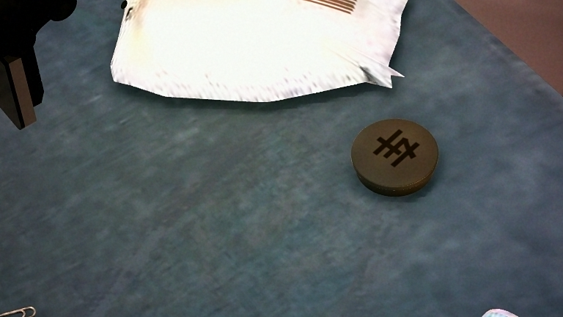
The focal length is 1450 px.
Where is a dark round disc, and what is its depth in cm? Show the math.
Position in the image: (404, 158)
Edges: (351, 157), (438, 157)
Size in the image = 438 - 351 = 87 px
Physical size: about 5.2 cm
Depth = focal length * physical size / size in the image = 1450 * 5.2 / 87 = 86.7 cm
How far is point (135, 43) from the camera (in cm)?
94.0
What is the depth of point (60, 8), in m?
0.51
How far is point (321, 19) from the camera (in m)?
0.94
